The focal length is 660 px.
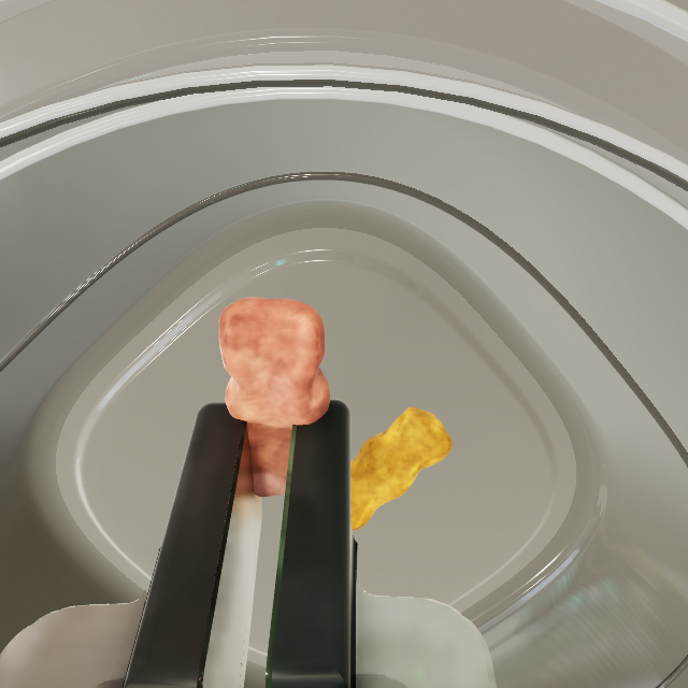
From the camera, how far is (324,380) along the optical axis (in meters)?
0.08

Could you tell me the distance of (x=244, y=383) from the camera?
0.243 feet

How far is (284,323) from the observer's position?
2.80 inches

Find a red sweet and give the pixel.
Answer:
(275,363)

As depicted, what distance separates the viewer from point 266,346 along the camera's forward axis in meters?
0.07

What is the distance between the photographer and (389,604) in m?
0.06

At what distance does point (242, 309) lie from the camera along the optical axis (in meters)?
0.07

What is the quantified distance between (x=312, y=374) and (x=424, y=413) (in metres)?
0.06

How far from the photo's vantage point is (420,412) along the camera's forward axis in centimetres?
12.7

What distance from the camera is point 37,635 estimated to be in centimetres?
6.0

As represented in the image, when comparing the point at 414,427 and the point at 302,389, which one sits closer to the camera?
the point at 302,389

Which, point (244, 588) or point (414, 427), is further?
point (414, 427)

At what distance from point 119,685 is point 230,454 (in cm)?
2.6

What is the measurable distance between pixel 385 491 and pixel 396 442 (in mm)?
11

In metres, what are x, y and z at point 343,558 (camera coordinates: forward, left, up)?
(0.063, 0.000, -0.021)

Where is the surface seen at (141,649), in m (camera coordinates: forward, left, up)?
(0.056, 0.017, -0.026)
